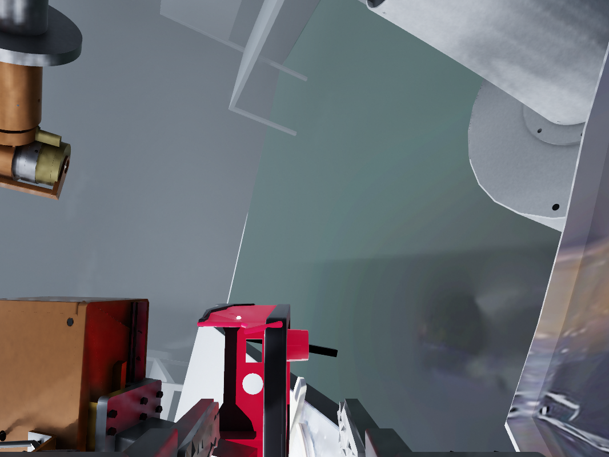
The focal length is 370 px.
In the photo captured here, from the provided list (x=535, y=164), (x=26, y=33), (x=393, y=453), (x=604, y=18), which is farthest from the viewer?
(x=535, y=164)

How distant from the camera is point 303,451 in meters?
0.496

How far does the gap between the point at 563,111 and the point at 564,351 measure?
0.518m

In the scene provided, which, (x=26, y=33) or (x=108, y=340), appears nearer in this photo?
(x=108, y=340)

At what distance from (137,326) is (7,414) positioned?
3.00 inches

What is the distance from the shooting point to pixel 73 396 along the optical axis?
6.84 inches

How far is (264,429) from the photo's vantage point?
12.5 centimetres

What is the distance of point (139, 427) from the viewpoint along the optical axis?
18.3 cm

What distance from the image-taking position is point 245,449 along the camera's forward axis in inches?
6.65

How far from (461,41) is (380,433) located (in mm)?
587

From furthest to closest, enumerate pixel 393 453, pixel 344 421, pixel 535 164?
pixel 535 164, pixel 344 421, pixel 393 453

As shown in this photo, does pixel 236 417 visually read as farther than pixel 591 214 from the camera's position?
No

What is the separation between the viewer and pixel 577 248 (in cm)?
26.9

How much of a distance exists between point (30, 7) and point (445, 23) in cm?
51.4

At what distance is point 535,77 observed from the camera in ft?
1.873

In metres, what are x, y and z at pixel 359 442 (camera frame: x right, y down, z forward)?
(0.014, 0.056, 0.094)

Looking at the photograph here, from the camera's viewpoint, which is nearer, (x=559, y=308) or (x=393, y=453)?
(x=393, y=453)

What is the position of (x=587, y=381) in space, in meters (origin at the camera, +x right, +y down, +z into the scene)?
(0.210, 0.114, 0.274)

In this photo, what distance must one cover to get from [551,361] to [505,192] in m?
0.567

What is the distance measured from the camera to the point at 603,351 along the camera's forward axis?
0.277m

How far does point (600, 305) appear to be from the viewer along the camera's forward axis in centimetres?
27.4

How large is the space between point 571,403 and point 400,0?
488 mm

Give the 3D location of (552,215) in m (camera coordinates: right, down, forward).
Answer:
(0.432, -0.022, 0.649)
